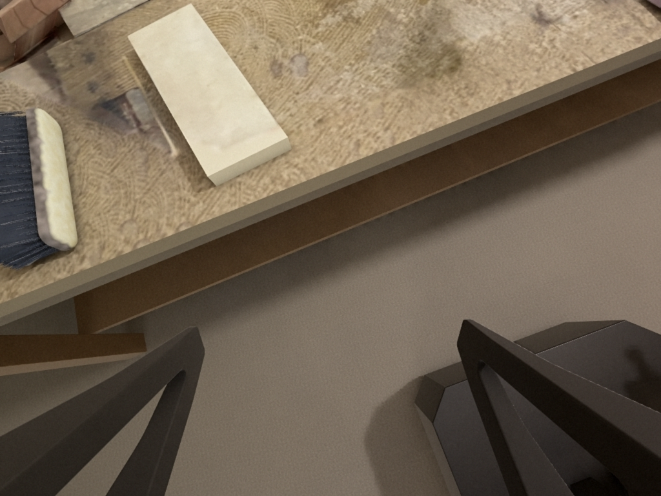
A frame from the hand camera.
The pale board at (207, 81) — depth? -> 33 centimetres.
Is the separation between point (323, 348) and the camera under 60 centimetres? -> No.
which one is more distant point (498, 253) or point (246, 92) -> Point (498, 253).
